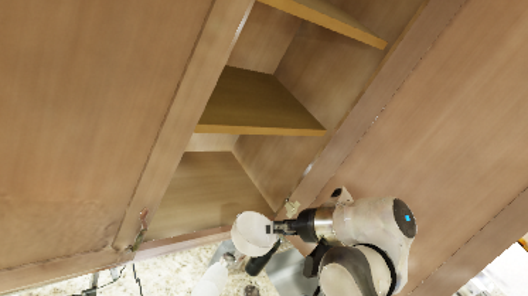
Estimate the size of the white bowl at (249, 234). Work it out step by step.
Actual size ~ 10.8 cm
Edge pixels: (233, 224), (274, 244)
Size in pixels = sqrt((274 - 233)**2 + (244 - 224)**2) = 46 px
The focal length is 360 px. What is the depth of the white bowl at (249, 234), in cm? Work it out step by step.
Depth = focal length * actual size / size in pixels = 360 * 10.8 / 46 = 84.5 cm
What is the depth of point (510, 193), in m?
0.704
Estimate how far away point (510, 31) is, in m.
0.669
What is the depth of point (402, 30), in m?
0.794
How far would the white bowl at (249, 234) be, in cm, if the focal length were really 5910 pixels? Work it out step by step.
Depth = focal length * actual size / size in pixels = 5910 * 10.8 / 46 = 1387.6 cm
